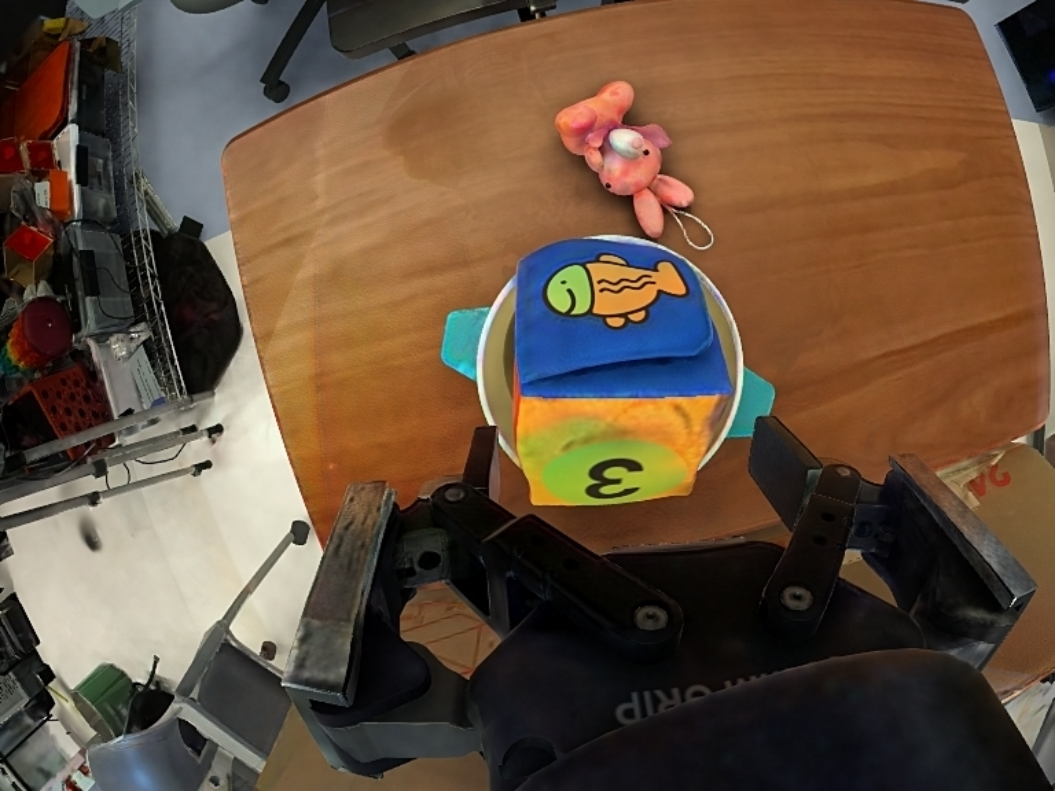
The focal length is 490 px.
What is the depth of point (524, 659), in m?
0.07
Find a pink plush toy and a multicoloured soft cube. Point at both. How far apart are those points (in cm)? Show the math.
Pink plush toy: at (606, 146), depth ≈ 23.2 cm
Multicoloured soft cube: at (600, 320), depth ≈ 16.7 cm
Offset in the image plane ≈ 10.5 cm
Depth offset = 23.2 - 16.7 = 6.5 cm
Distance = sqrt(offset in the image plane^2 + depth offset^2) = sqrt(10.5^2 + 6.5^2) = 12.3 cm
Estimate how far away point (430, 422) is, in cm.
29.7
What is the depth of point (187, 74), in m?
0.99
